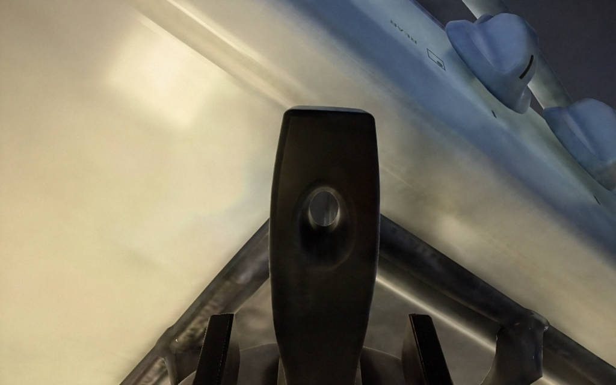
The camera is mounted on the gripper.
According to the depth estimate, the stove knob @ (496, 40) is 21.1 cm from the camera.
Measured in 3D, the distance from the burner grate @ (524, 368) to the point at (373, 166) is 16.7 cm.
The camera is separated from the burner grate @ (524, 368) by 19.9 cm.
